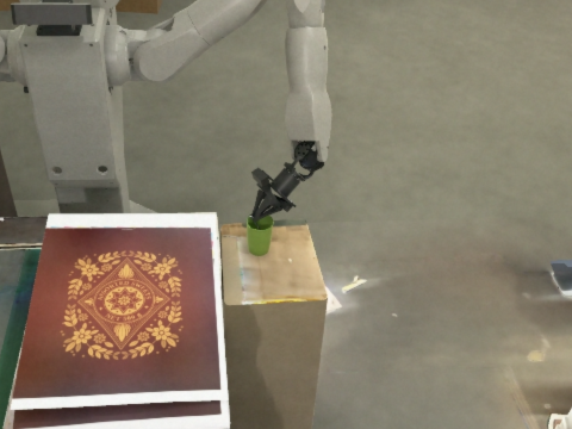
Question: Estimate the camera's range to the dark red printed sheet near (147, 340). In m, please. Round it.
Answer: 1.4

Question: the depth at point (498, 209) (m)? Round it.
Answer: 3.3

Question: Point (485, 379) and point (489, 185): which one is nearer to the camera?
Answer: point (485, 379)

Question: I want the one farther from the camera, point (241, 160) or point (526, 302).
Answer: point (241, 160)

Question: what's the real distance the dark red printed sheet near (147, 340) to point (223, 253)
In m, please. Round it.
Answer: 0.5

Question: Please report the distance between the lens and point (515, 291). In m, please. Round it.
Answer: 2.9

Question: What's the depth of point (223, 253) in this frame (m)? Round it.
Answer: 1.9

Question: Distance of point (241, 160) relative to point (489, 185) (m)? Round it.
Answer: 1.2

